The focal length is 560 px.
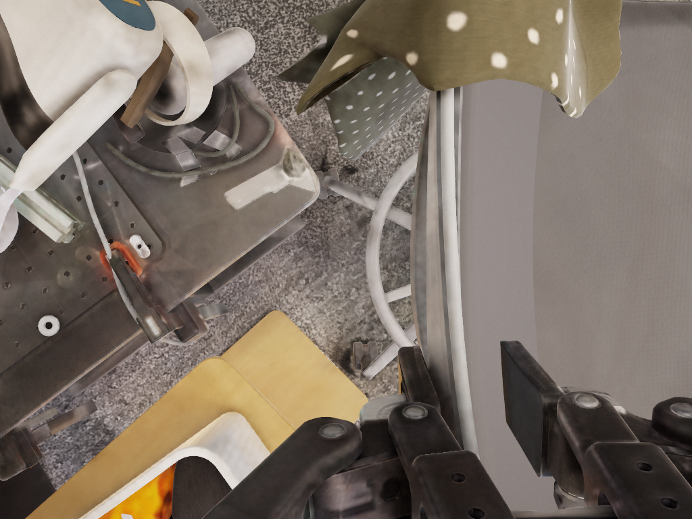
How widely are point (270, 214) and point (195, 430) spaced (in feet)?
0.840

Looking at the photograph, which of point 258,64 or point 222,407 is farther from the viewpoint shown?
point 258,64

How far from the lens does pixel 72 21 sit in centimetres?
32.9

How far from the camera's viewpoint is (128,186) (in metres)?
0.545

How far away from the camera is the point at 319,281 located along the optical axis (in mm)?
1295

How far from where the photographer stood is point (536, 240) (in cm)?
56.0

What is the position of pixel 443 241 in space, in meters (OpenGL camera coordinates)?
(0.025, 0.005, -0.143)

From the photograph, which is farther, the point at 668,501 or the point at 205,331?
the point at 205,331

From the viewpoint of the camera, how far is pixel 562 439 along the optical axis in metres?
0.125

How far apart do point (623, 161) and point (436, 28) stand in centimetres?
48.8

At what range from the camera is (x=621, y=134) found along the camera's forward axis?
0.558 meters

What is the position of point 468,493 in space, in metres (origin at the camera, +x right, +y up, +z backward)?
(0.020, -0.037, -0.090)

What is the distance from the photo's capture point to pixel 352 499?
0.381 ft

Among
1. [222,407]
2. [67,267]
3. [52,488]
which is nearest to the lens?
[67,267]

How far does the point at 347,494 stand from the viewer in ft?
0.379

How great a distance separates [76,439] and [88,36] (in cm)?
116.7

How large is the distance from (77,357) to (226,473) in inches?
7.92
